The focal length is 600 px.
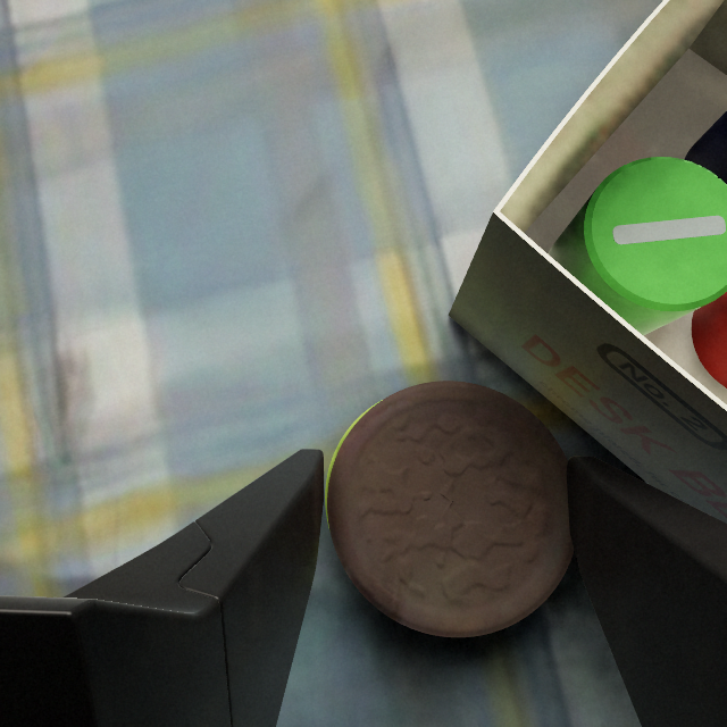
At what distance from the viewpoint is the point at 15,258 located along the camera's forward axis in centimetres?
14.0

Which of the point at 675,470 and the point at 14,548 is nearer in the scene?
the point at 675,470

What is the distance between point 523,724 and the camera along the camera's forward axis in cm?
12.0

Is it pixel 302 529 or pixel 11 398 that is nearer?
pixel 302 529

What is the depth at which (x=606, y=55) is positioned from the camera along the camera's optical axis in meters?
0.144

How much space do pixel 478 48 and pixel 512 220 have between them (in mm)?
64

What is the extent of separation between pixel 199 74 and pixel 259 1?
0.024m

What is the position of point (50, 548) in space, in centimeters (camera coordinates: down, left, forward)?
(3.9, 6.6, 12.7)

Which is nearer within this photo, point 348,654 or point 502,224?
point 502,224

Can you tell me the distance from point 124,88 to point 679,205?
12.7 centimetres

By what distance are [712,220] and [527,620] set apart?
8.3cm

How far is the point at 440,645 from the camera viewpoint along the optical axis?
12.3 centimetres

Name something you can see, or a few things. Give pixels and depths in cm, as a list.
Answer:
- dark brown round cookie (453, 563): 10.5 cm

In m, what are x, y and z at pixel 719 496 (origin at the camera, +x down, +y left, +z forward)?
(0.022, -0.060, 0.102)

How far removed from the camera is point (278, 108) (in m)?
0.145

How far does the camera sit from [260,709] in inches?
2.93

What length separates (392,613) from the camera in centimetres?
10.3

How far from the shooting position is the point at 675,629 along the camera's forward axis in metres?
0.074
